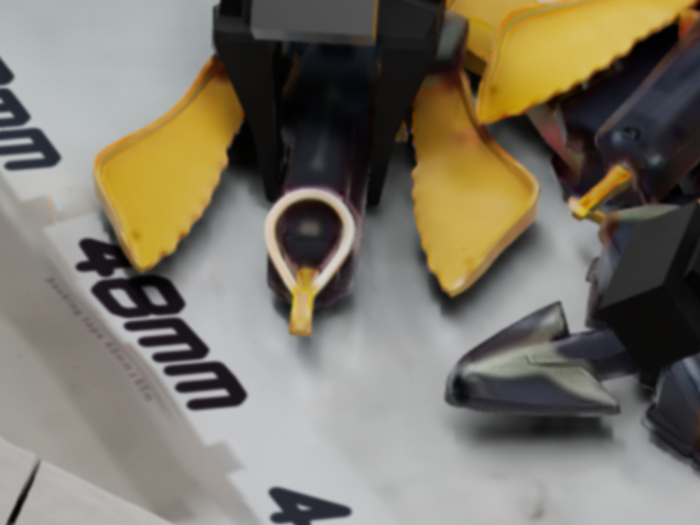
distance camera the spot at (483, 41)
Measure in metres. Format: JSON
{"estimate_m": 1.50}
Please estimate how far the spot at (195, 111) lies from the spot at (388, 340). Measure in metres. Format: JSON
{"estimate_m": 0.13}
Tell me if the spot at (218, 311) is nearer to the camera than 2m. Format: JSON
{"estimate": true}
Could you work out the distance between the spot at (140, 480) and the spot at (151, 149), in metres? Format: JSON
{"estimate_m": 0.16}
how far away is the spot at (195, 111) from the camera in this shot
Measure in metres. Format: JSON
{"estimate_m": 1.47}
how far away is the spot at (388, 340) from the camera in this shot
Measure in metres. Format: JSON
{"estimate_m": 1.40}
How far into the scene is the spot at (151, 149), counting from the camera, in metres? Format: JSON
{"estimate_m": 1.45}
